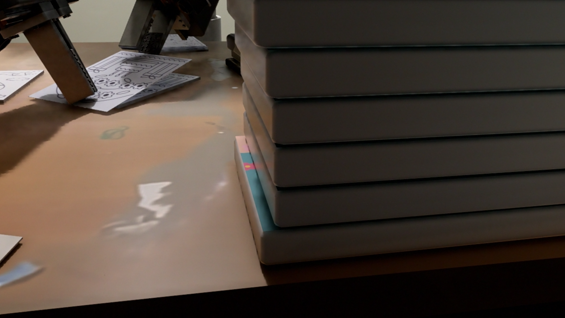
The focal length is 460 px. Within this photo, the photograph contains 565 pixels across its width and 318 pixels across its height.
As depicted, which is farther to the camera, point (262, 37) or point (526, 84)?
point (526, 84)

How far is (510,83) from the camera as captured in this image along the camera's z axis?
0.18m

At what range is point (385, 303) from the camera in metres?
0.21

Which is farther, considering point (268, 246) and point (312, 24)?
point (268, 246)

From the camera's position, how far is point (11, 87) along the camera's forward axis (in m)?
0.43

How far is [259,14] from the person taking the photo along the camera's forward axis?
0.15 meters

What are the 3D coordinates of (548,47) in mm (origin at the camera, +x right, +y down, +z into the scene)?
(102, -43, 176)

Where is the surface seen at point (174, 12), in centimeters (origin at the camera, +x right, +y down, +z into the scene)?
(-12.1, -16.3, 50.9)

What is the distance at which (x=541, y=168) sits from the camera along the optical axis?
7.68 inches

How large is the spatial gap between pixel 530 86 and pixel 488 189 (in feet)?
0.15

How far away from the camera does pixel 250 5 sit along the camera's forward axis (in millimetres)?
156

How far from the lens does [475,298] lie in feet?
0.70

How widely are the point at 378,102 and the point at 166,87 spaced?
1.034 ft

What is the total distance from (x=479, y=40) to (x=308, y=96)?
0.07 m

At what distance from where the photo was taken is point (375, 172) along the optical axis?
18.0cm

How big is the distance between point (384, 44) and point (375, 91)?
0.02 metres

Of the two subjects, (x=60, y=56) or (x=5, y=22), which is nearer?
(x=5, y=22)
